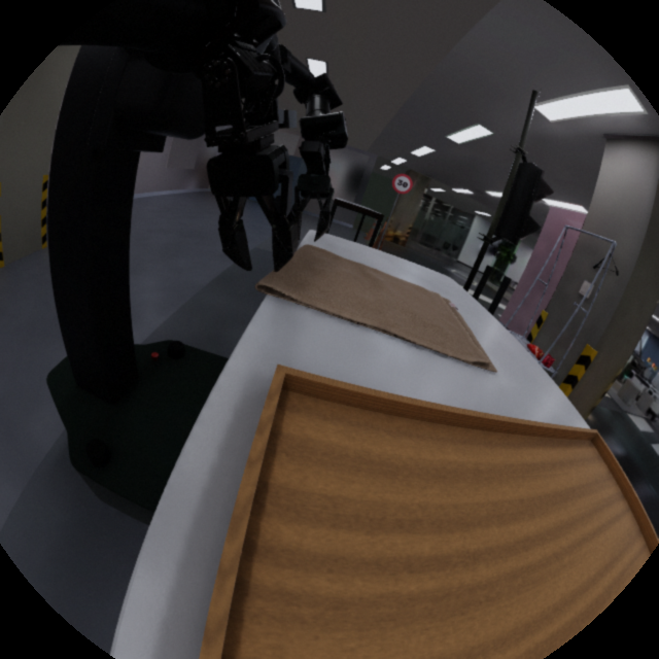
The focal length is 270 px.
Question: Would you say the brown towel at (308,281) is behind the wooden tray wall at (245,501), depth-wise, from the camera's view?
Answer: Yes

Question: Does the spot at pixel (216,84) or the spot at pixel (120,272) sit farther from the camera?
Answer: spot at pixel (120,272)

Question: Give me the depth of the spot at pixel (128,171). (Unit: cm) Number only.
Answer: 39.2

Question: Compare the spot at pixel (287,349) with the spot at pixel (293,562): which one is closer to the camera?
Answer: spot at pixel (293,562)

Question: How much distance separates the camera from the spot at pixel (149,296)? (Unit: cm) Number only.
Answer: 163.4

